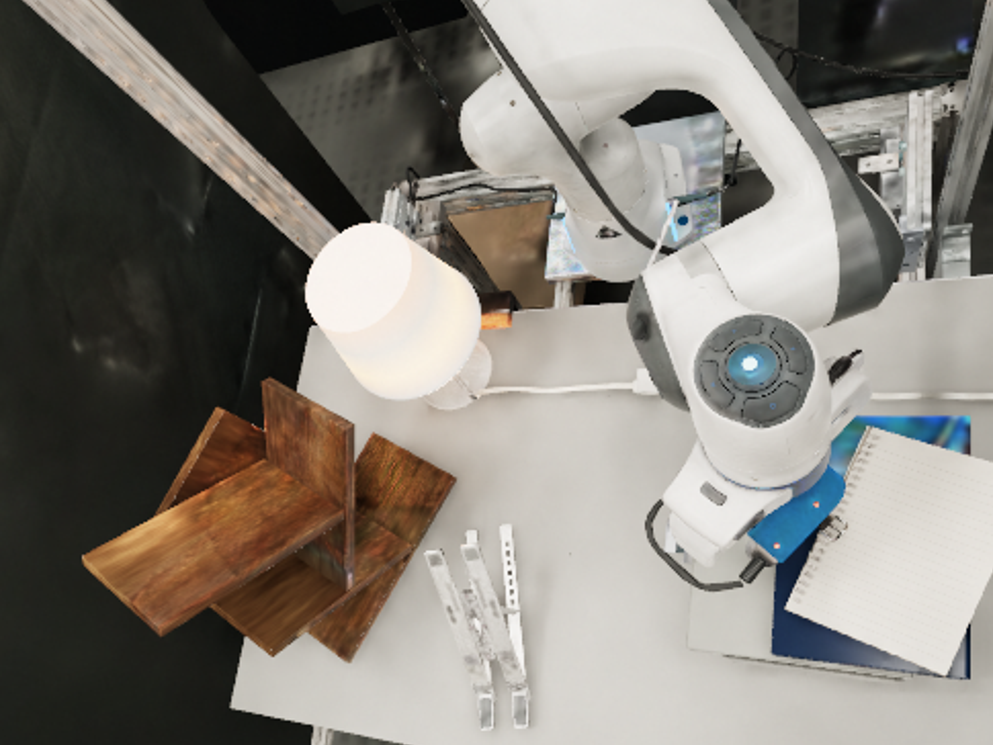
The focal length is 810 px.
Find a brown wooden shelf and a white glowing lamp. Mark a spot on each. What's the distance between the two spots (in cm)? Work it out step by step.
Brown wooden shelf: at (273, 494), depth ~ 95.1 cm
White glowing lamp: at (373, 310), depth ~ 90.2 cm
Gap in the image plane ~ 23.9 cm
Depth gap = 95.1 - 90.2 = 4.9 cm
Distance = sqrt(gap in the image plane**2 + depth gap**2) = sqrt(23.9**2 + 4.9**2) = 24.4 cm
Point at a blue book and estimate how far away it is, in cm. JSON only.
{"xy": [815, 641], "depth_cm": 74.2}
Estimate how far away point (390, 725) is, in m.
1.069
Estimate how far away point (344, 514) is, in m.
0.943
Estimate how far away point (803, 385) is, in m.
0.488
